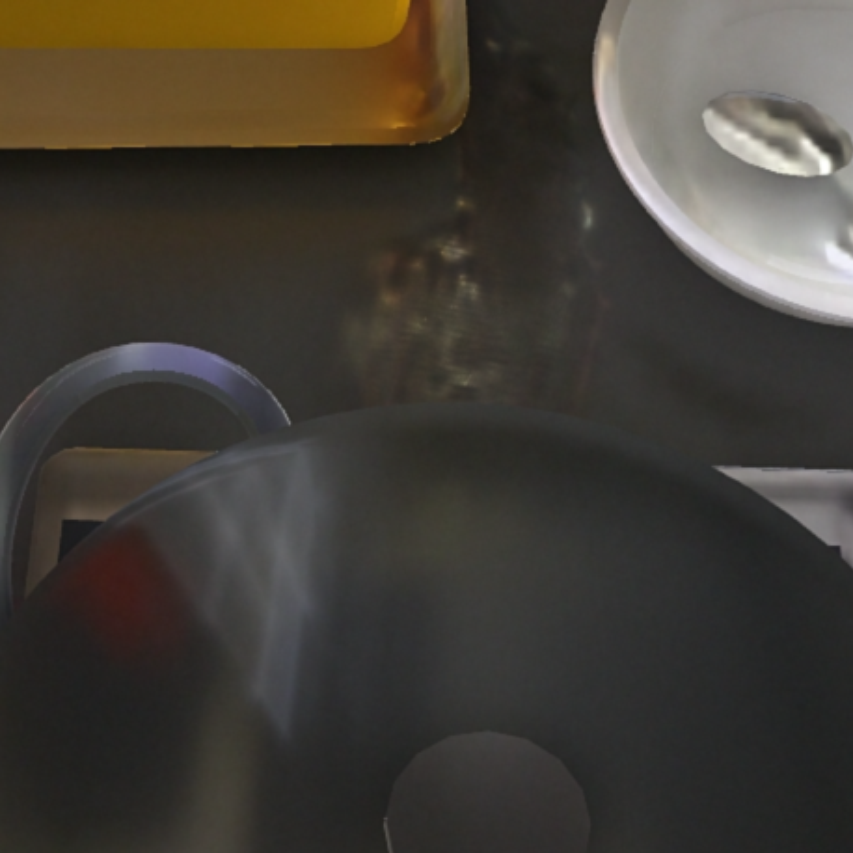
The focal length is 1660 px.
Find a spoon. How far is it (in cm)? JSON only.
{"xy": [803, 138], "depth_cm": 63.4}
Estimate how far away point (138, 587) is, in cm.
42.5
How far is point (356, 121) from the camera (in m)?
0.64
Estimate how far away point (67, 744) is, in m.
0.40
